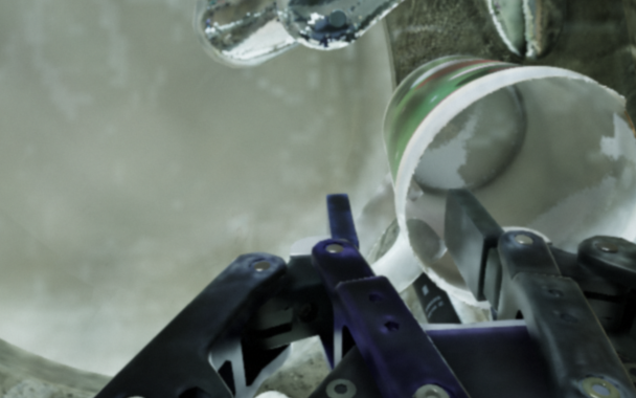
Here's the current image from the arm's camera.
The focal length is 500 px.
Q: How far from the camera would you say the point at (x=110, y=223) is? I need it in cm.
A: around 41.3 centimetres
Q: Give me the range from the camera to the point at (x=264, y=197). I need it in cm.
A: around 42.5 centimetres
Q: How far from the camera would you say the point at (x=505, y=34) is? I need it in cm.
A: around 24.8 centimetres
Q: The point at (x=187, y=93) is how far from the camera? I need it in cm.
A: around 40.6 centimetres
